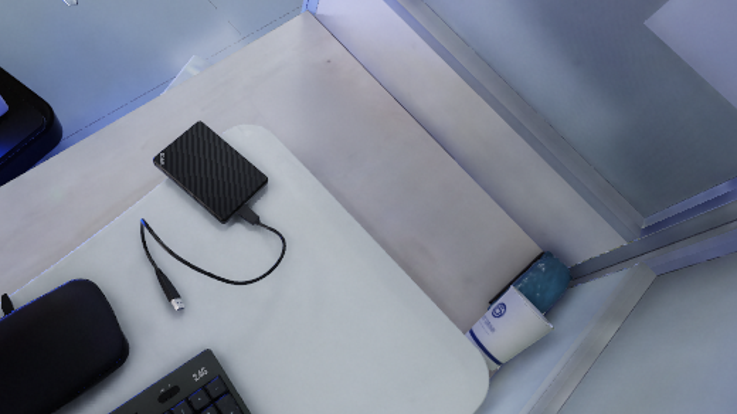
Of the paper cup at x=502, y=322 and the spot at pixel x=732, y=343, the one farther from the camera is the paper cup at x=502, y=322.
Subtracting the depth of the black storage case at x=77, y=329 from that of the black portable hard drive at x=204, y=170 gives 119 millimetres.
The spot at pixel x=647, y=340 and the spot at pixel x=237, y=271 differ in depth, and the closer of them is the spot at pixel x=647, y=340.
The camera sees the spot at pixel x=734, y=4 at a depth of 415 millimetres.
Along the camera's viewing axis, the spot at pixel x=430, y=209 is 727 millimetres out.
